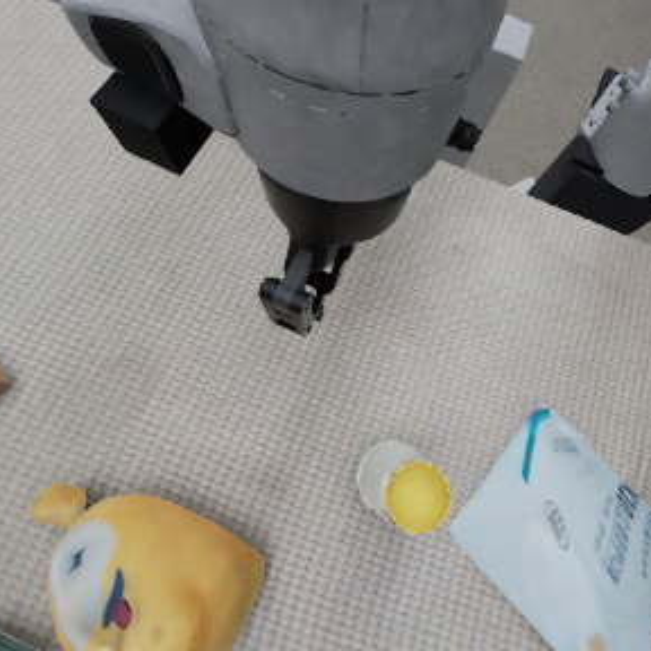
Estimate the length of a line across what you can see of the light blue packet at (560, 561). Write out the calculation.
Actual size ≈ 18.6 cm
Endpoints: (515, 607), (632, 490)
Size in the image = √((632 - 515)² + (607 - 490)²) = 165 px
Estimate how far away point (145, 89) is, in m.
0.131
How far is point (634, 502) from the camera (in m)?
0.406
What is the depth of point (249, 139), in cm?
11.6
